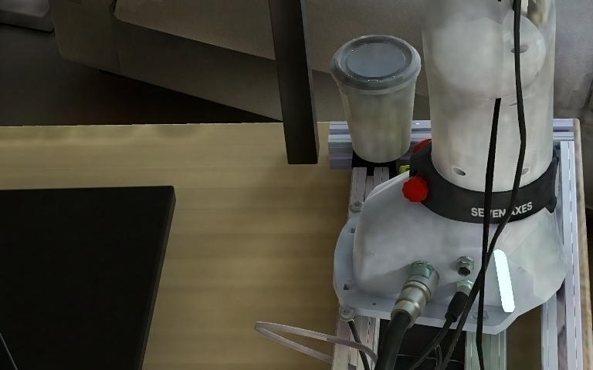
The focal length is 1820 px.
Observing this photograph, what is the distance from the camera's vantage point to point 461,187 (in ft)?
5.350

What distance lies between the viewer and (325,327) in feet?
5.865

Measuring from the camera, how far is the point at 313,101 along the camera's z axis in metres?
1.950

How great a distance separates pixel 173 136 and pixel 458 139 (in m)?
0.531

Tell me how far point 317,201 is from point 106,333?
0.289 m

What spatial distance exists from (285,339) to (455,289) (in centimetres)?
17.0

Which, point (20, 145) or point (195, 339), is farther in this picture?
point (20, 145)

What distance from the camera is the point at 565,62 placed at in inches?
109.40

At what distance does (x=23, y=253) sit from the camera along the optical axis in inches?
74.17

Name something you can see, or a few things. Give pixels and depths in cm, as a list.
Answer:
- tub (374, 115): 185.9 cm

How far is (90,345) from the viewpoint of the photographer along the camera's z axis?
69.69 inches

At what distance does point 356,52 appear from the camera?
187.3 cm

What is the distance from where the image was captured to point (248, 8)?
9.798 feet

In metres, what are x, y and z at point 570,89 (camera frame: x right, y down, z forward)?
(0.417, -0.146, 2.768)

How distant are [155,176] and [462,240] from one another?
456 millimetres

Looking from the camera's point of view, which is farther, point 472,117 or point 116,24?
point 116,24

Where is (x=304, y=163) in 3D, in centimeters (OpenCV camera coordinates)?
(0.9, -2.4, 198.5)

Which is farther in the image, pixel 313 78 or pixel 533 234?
pixel 313 78
